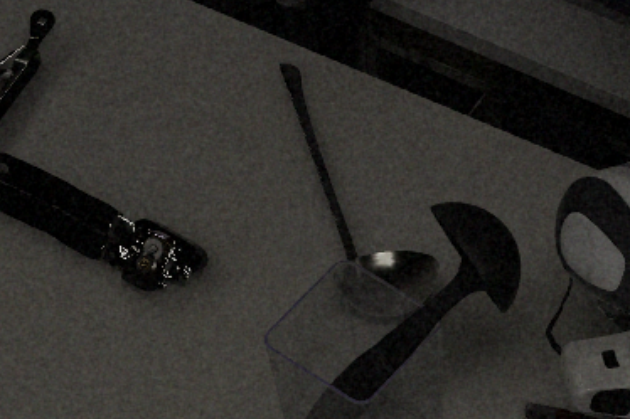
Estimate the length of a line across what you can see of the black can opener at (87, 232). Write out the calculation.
Physical size ≈ 5.0 cm
Opposite edges: (78, 252), (103, 202)
Size in pixels = √((103 − 78)² + (252 − 202)²) = 56 px
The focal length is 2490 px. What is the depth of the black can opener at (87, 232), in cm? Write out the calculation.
Depth = focal length × physical size ÷ size in pixels = 2490 × 5.0 ÷ 56 = 222.3 cm
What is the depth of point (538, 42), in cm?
226.6
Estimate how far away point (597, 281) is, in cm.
180.8
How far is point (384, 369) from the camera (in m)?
1.948
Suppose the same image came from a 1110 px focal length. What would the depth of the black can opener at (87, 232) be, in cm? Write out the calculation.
Depth = focal length × physical size ÷ size in pixels = 1110 × 5.0 ÷ 56 = 99.1 cm
